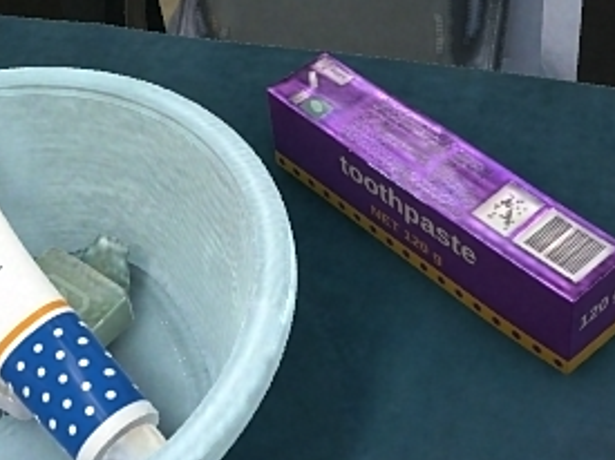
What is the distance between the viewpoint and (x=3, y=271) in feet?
1.687

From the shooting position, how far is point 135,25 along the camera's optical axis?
2.983 feet

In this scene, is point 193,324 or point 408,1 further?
point 408,1

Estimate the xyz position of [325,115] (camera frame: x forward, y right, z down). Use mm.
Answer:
(572, 8, -54)

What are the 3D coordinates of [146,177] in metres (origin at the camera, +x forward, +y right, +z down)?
(0.556, -0.073, -0.024)

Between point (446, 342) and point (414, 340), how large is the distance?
1.4 centimetres

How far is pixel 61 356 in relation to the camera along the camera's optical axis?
1.618 ft

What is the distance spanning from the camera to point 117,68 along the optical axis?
2.257 feet

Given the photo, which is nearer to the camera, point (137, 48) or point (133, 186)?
point (133, 186)

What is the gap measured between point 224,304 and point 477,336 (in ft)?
0.366

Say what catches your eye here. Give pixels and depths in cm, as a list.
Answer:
- purple toothpaste box (464, 235): 52.1 cm

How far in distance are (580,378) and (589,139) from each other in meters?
0.143

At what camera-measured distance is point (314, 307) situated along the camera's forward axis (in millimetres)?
562

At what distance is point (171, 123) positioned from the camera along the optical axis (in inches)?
20.70

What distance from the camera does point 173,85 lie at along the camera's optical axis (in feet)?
2.208

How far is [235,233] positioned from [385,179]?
81 mm

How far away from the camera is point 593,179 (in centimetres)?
59.7

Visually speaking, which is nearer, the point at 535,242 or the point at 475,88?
the point at 535,242
